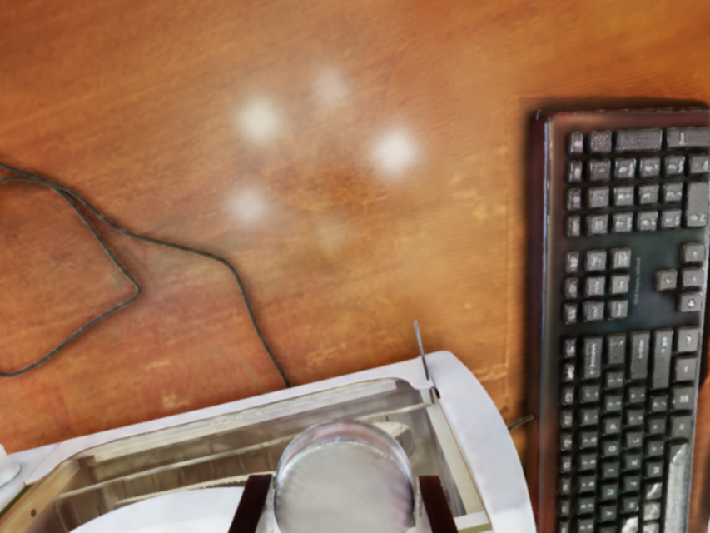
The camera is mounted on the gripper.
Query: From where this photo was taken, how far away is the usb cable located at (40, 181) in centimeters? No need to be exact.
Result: Approximately 36 centimetres
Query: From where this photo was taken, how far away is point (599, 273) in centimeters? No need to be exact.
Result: Approximately 38 centimetres
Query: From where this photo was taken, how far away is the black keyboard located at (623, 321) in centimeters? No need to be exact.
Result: Approximately 39 centimetres
